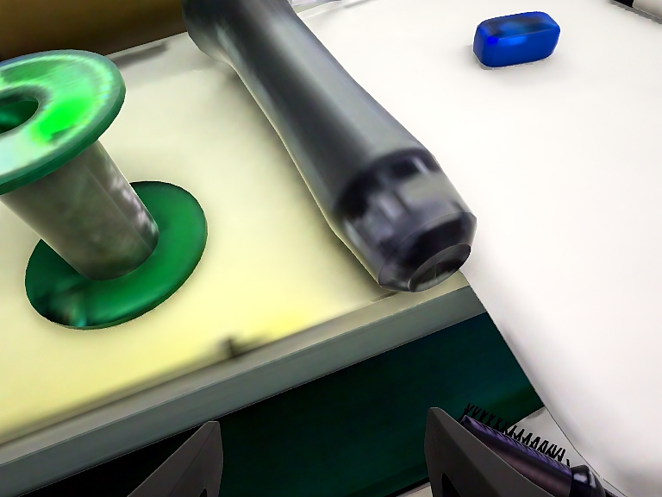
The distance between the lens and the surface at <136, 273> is 17.3 cm.
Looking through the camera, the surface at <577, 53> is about 23.7 cm away.
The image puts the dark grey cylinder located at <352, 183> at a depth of 13.8 cm.
